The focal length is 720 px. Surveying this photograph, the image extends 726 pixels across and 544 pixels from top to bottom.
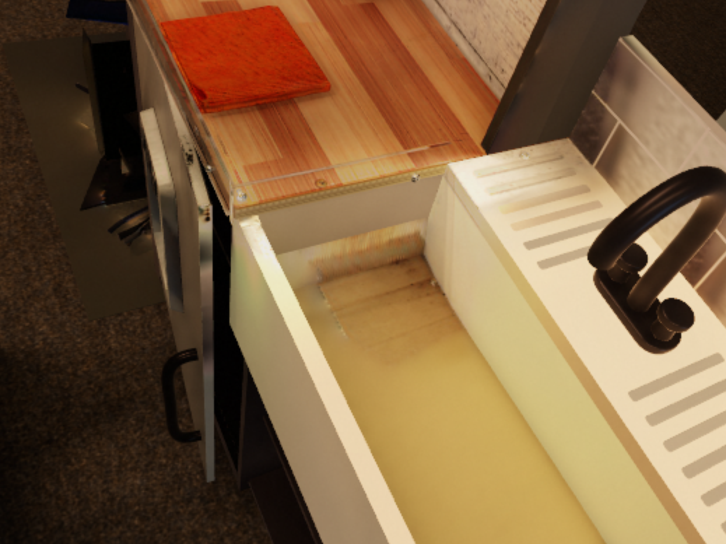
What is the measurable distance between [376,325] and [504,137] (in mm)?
173

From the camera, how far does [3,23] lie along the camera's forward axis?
133.2cm

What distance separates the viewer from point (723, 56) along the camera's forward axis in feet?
5.608

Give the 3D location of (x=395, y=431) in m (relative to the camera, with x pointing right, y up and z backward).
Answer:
(0.023, -0.112, -0.501)

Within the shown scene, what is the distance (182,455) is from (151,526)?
90mm

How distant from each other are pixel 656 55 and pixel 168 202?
142.8 cm

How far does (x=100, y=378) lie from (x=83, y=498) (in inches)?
6.18

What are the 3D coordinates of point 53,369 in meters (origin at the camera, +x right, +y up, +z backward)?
(-0.391, -0.125, -0.950)

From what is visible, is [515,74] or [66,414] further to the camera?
[66,414]

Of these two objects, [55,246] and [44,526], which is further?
[55,246]

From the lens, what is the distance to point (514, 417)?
0.520m

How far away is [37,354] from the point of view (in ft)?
3.146

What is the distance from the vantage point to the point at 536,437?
511 mm

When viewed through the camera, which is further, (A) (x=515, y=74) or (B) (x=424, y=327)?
(B) (x=424, y=327)

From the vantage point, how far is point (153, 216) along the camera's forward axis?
0.763 meters

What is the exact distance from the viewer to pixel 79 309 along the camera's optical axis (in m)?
1.007

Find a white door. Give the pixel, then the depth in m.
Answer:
(176, 174), 0.571 m

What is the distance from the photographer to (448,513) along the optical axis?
466 mm
